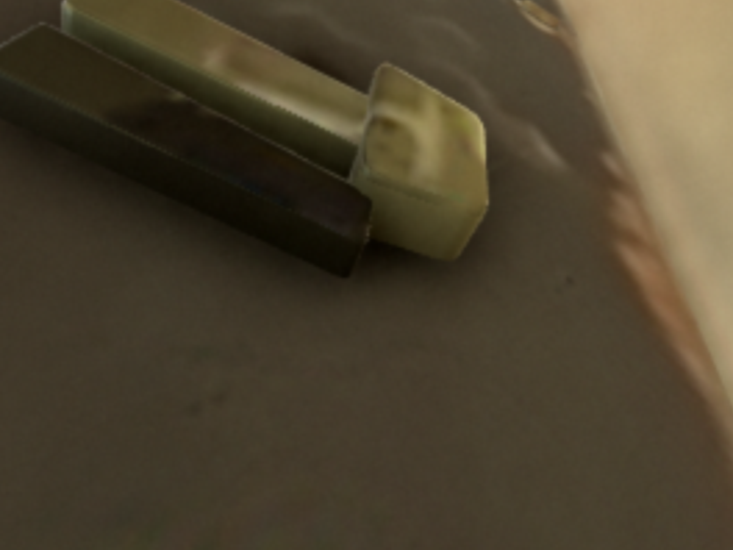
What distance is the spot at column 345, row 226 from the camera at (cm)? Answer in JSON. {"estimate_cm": 7.1}
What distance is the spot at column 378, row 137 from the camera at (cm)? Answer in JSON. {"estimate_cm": 7.4}
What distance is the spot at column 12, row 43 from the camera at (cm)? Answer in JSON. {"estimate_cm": 7.4}
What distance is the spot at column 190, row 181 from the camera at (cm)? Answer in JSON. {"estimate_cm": 7.3}
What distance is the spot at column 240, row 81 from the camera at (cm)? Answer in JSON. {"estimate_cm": 7.8}
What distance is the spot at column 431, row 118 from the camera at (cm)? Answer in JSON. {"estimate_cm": 8.0}
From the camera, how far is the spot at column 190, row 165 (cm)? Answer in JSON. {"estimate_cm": 7.1}
